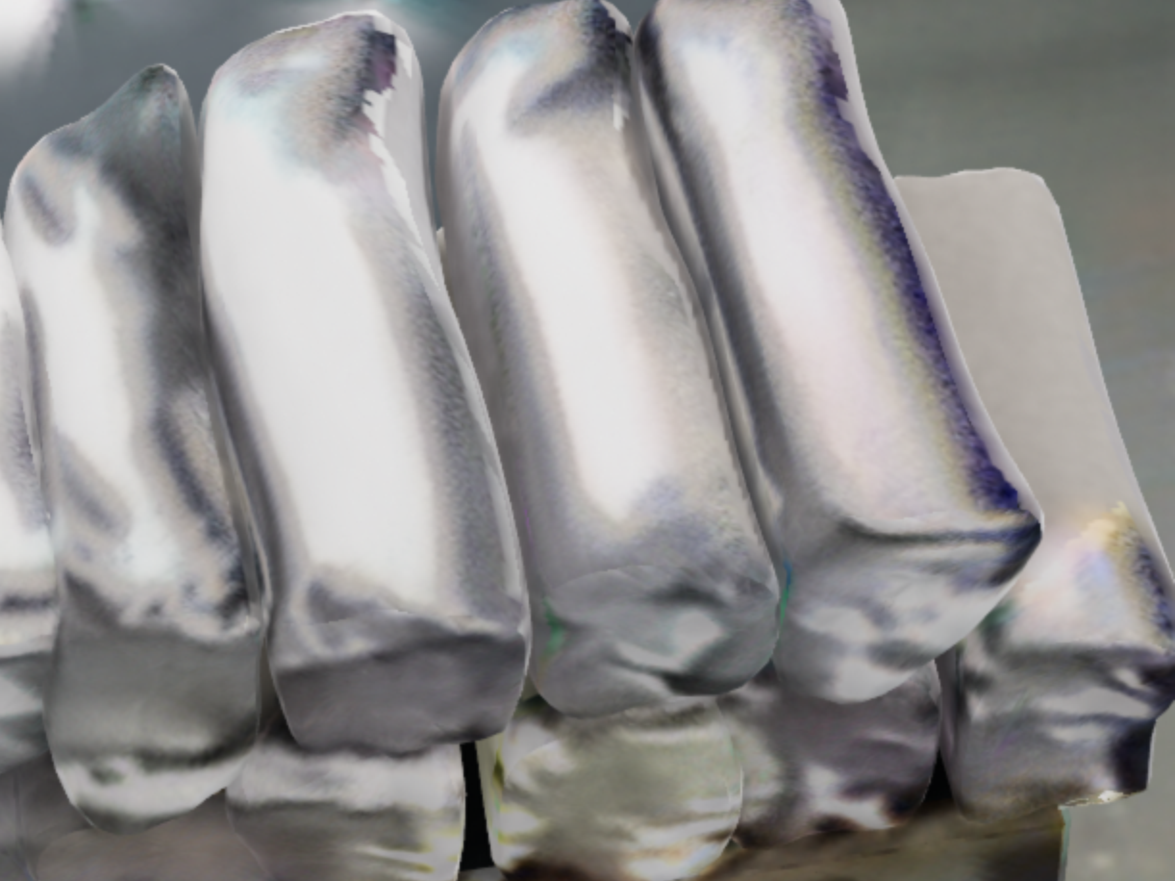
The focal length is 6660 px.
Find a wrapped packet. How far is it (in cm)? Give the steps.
Location: (354, 460)
Endpoints: (274, 32), (423, 746)
Size in pixels = sqrt((423 - 274)^2 + (746 - 32)^2) = 729 px
Actual size: about 20.9 cm
Distance = focal length * actual size / size in pixels = 6660 * 20.9 / 729 = 190.9 cm
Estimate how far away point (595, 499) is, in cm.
177.0
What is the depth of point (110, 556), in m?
1.77
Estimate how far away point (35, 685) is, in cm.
178.2
